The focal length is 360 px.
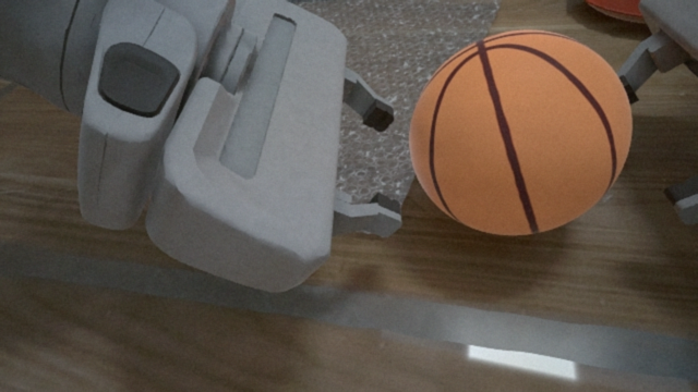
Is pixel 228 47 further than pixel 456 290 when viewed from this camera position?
No

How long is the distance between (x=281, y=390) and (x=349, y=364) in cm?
3.9

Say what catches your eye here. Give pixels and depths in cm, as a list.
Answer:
- orange ball (494, 125): 16.6 cm

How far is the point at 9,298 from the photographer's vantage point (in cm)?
26.7

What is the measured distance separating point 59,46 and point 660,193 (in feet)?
1.12

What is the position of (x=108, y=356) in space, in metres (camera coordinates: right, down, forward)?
(-0.149, 0.100, 0.225)

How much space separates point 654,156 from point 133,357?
1.244ft

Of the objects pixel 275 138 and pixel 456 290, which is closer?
pixel 275 138

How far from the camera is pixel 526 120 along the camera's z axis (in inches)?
6.34

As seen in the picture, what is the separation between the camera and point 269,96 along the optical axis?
0.19m

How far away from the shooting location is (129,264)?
271 mm

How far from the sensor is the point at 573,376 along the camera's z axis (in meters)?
0.18

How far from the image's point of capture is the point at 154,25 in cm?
14.1

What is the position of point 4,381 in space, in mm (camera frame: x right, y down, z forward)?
(-213, 115, 225)

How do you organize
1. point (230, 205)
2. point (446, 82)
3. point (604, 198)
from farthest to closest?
point (604, 198)
point (446, 82)
point (230, 205)

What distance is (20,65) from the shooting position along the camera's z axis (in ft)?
0.48

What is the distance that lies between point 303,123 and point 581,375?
0.19 metres

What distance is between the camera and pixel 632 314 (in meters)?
0.20
